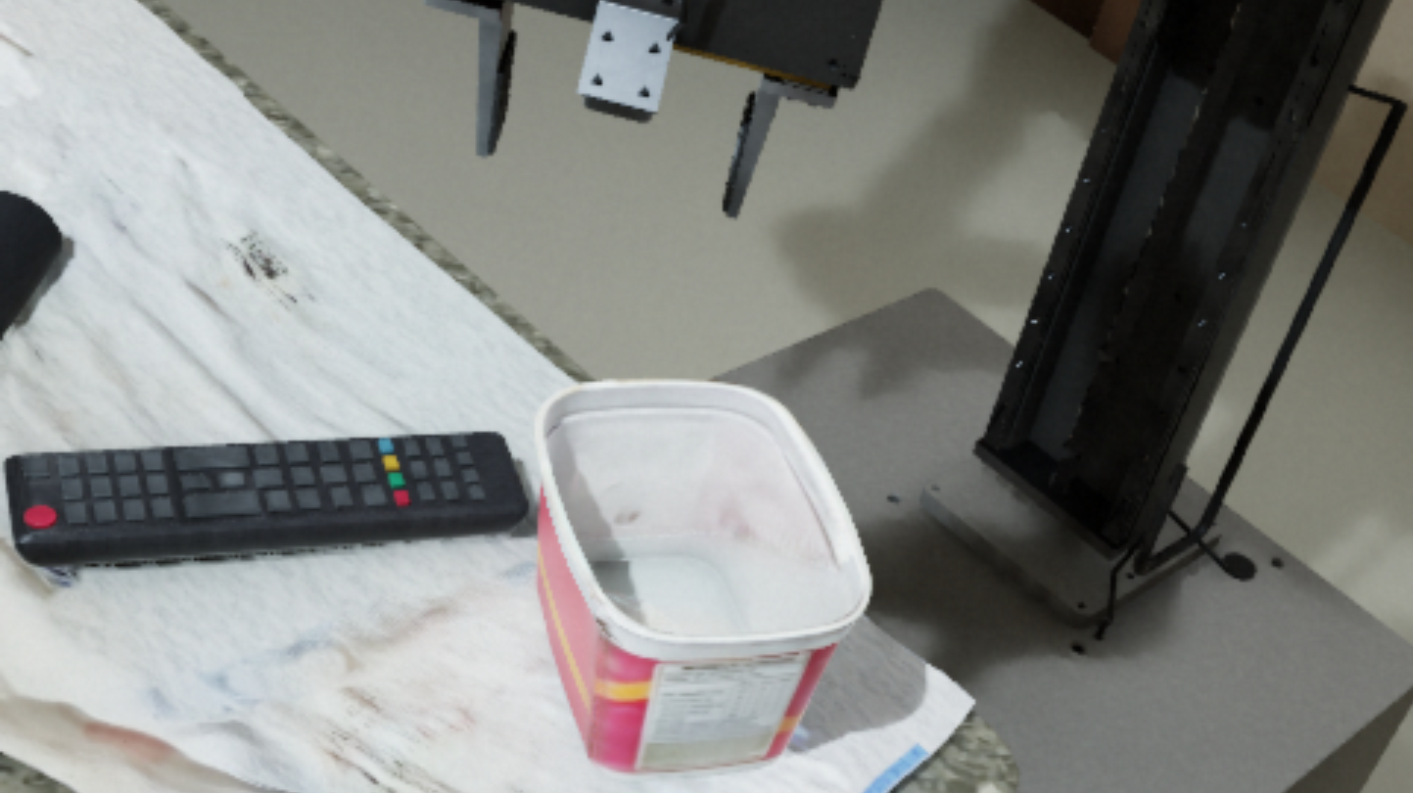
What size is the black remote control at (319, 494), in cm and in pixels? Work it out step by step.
Actual size ≈ 16.9 cm
Endpoints: (9, 511), (522, 484)
Size in pixels = √((522 - 9)² + (511 - 484)²) = 514 px
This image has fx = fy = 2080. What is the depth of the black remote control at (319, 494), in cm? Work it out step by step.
Distance from the camera = focal length × actual size / size in pixels = 2080 × 16.9 / 514 = 68.4 cm
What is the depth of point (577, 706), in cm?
68.9
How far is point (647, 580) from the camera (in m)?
0.757
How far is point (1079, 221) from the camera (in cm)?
142.6
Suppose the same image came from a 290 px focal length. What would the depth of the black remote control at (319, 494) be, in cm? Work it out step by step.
Distance from the camera = focal length × actual size / size in pixels = 290 × 16.9 / 514 = 9.5 cm
